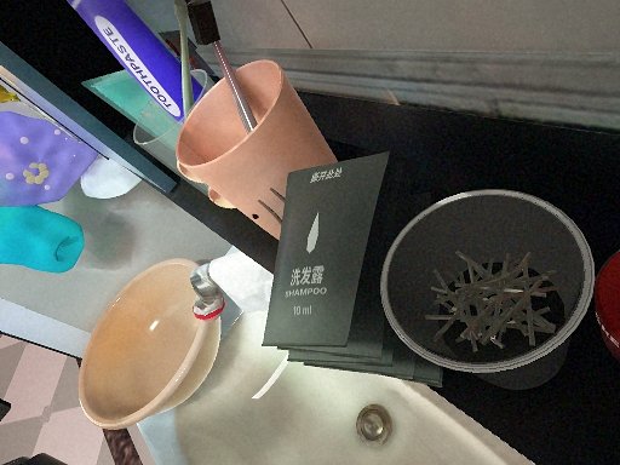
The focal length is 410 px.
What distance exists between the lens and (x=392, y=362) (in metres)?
0.187

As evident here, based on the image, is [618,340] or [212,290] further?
[212,290]

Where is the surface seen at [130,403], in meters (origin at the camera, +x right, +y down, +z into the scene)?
(-0.320, 0.305, 0.731)

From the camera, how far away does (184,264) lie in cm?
76.2

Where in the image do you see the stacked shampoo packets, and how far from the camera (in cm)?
[302, 279], 19.2 cm

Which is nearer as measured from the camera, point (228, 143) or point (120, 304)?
point (228, 143)

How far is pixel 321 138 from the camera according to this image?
0.262 m

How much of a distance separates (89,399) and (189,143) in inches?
24.68

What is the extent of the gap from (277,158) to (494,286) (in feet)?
0.425

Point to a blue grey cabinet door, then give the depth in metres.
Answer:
(52, 99), 0.344 metres

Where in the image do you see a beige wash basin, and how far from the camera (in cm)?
(135, 377), 78.8 cm

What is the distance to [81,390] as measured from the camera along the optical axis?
714 millimetres

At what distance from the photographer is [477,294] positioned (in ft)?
0.535

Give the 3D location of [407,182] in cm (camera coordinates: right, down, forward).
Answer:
(4.9, -2.5, 20.6)

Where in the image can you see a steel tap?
(211, 292)

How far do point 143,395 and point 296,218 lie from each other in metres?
0.693

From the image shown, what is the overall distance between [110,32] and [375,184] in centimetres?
23.0

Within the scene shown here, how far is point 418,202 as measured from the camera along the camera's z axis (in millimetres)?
215

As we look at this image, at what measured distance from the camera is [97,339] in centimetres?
78.8

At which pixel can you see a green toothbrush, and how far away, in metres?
(199, 11), 0.247 metres

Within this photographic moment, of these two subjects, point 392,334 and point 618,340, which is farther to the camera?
point 392,334

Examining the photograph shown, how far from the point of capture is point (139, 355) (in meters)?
0.818

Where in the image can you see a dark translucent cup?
(510, 264)
